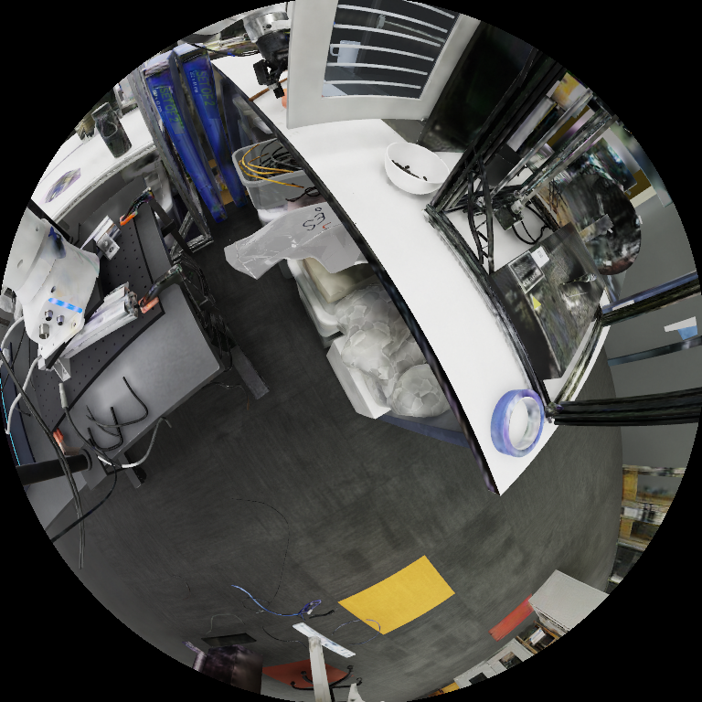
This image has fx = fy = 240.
Q: Which is the more faraway one, the plastic bag at x=251, y=258 or the spot at x=359, y=349?
A: the spot at x=359, y=349
Q: Depth of the blue carton at x=183, y=132 from the viewer? I need it in cm.
A: about 52.1 cm
Q: Please tell me the depth of the blue tape roll at x=530, y=443 as seen from the camera. I need it in cm.
A: about 28.2 cm
Q: How much distance separates the camera from the spot at x=250, y=324? I need it in cm.
A: about 112.1 cm
